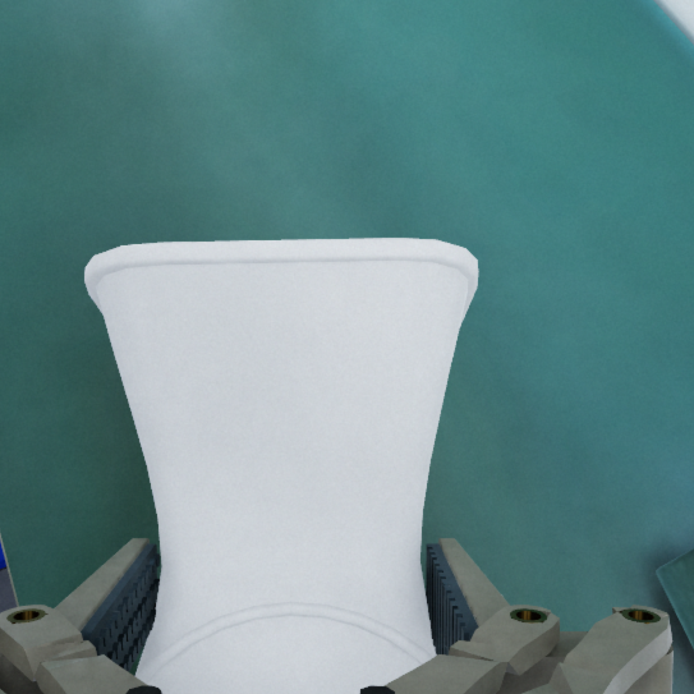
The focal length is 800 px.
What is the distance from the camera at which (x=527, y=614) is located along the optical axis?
134mm

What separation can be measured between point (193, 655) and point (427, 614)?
0.054 metres

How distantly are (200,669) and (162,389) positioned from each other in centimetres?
6.3

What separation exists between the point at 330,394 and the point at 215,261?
39 millimetres

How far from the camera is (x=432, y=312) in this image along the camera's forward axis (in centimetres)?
17.3

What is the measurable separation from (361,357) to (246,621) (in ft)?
0.214

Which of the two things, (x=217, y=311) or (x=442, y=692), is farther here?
(x=217, y=311)

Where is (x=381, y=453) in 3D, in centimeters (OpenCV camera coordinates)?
(0.8, 2.4, 18.3)

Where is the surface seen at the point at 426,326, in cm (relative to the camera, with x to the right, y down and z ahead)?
(1.7, -0.4, 17.3)

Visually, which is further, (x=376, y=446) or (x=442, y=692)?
(x=376, y=446)

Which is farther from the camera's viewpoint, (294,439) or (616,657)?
(294,439)

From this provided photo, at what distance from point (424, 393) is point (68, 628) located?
0.090 meters

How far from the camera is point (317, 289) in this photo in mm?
168

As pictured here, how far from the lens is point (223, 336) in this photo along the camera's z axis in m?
0.171

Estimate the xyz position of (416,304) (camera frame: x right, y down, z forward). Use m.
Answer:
(0.015, -0.009, 0.171)

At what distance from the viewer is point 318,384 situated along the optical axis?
0.176 meters

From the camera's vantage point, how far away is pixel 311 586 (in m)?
0.183

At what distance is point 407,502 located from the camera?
188 mm

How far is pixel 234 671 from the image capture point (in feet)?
0.578

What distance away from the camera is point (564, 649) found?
0.425 ft

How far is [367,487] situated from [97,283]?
0.076m
